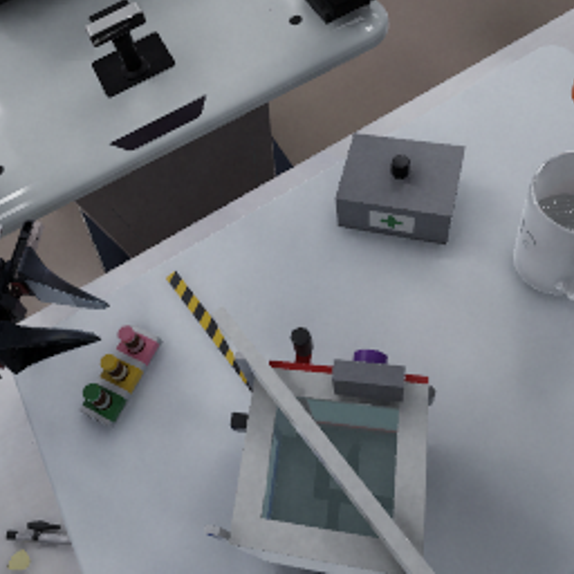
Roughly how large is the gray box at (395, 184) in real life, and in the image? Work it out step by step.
Physical size ~ 11.3 cm
Edge pixels: (341, 175), (456, 194)
Size in the image = sqrt((456 - 341)**2 + (194 - 175)**2) = 117 px
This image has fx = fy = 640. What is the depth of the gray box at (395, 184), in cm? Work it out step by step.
Depth = focal length * physical size / size in the image = 640 * 11.3 / 117 = 61.8 cm
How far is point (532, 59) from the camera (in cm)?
74.5
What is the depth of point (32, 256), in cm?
55.4
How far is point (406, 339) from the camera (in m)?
0.618
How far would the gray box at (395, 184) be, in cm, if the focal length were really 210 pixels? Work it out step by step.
Depth = focal length * physical size / size in the image = 210 * 11.3 / 117 = 20.3 cm
